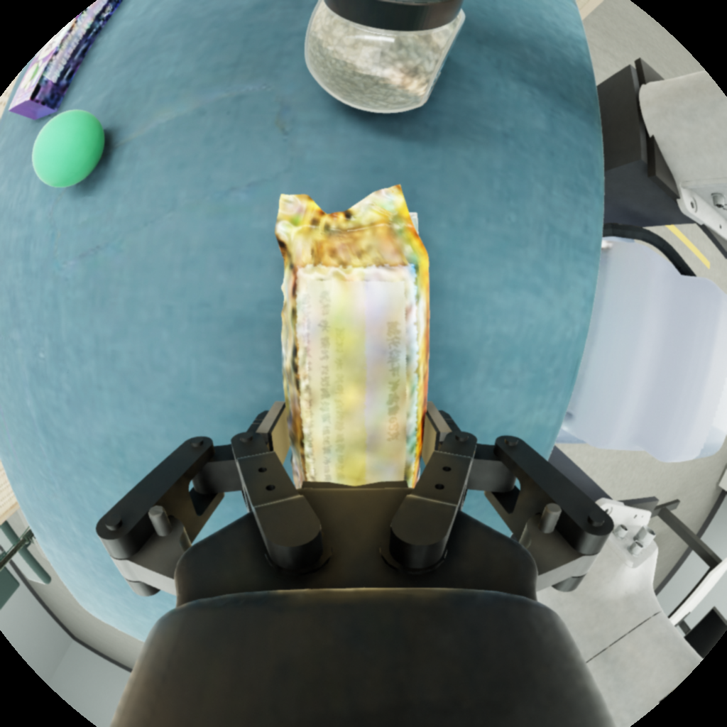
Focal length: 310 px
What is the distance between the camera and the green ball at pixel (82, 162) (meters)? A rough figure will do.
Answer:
about 0.12 meters
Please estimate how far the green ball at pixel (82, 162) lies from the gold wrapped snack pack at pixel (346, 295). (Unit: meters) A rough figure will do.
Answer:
about 0.23 meters
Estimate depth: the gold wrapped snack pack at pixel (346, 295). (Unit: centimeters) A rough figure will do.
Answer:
about 11 centimeters
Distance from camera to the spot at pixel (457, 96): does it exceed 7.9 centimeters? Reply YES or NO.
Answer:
YES
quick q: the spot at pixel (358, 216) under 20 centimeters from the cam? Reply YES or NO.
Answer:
YES
